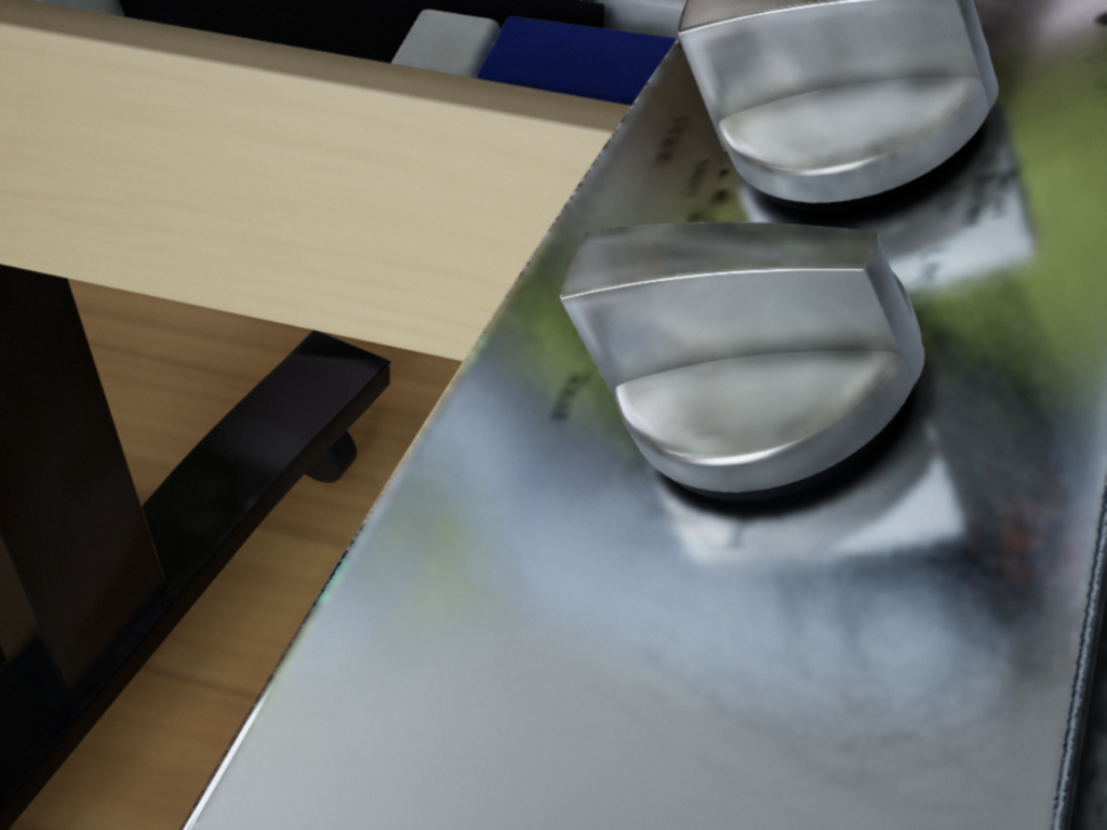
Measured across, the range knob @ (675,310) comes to 5.4 cm.
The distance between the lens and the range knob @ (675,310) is 30.1 cm.
